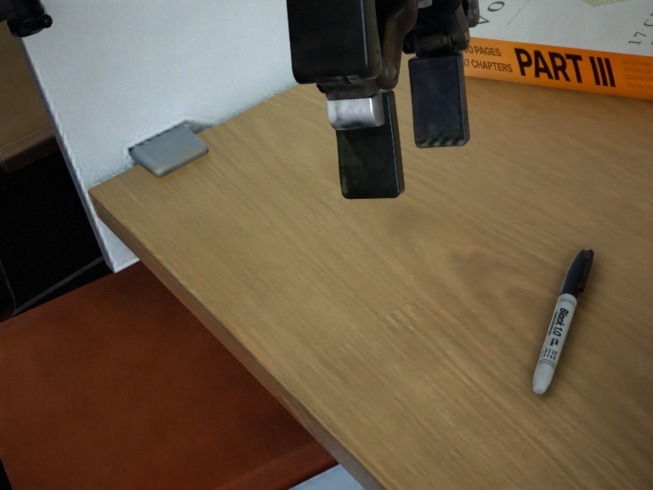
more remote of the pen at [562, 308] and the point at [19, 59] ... the point at [19, 59]
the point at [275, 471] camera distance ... 4.2 feet
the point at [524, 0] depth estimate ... 4.0 feet
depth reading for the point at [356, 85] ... 1.6 feet
